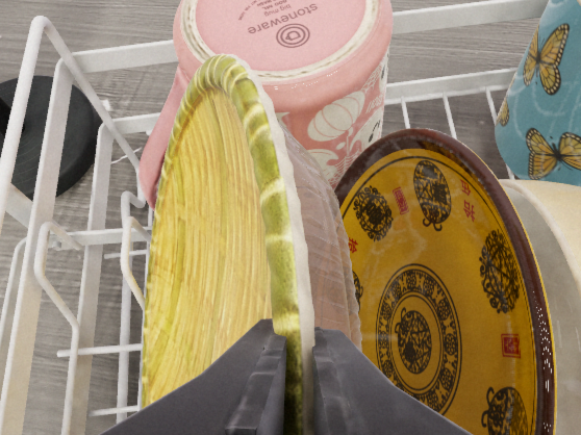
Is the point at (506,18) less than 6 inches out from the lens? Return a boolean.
false
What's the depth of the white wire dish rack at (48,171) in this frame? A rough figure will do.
approx. 10 inches
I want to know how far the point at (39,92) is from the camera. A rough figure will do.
approx. 15 inches
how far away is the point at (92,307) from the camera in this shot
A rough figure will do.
approx. 11 inches
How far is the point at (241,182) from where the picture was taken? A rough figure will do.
approx. 6 inches
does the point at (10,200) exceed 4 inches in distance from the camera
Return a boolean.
true
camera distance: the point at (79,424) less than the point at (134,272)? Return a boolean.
true
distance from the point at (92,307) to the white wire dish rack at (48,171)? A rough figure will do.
approx. 3 inches
